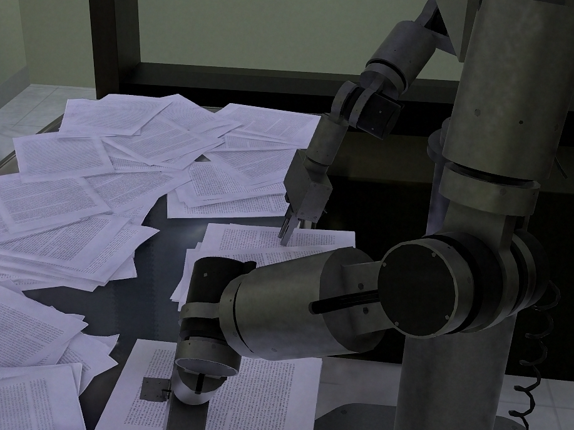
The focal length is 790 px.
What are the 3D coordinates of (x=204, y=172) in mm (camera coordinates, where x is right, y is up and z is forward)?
(-191, 98, 1809)

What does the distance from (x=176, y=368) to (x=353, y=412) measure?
3.038 feet

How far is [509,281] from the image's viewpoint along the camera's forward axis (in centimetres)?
60.6

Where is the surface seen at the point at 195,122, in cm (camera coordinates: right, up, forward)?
(-24.1, 24.4, 206.7)

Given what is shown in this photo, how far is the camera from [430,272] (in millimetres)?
580

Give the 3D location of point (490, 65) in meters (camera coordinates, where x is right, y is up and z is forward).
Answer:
(0.145, 0.106, 0.566)

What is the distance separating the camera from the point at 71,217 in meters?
1.597

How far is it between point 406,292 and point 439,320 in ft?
0.111

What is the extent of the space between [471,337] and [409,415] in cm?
19.8

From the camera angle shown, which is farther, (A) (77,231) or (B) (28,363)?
(A) (77,231)

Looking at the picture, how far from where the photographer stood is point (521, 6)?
1.798 ft

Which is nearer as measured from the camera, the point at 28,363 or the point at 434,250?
the point at 434,250

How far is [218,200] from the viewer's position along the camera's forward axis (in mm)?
1690

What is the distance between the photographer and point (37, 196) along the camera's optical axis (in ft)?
5.512

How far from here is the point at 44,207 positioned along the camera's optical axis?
1.635 m

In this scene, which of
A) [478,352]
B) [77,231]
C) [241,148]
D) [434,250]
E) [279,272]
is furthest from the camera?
[241,148]

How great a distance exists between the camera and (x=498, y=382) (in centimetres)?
121.5

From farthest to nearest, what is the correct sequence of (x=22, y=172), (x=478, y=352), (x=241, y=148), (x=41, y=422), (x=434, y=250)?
(x=241, y=148) > (x=22, y=172) > (x=478, y=352) > (x=41, y=422) > (x=434, y=250)

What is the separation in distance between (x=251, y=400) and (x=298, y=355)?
492 millimetres

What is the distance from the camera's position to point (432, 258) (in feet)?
1.896

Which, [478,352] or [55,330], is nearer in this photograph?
[478,352]

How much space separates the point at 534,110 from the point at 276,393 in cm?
70.3

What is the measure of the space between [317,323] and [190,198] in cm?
110.9
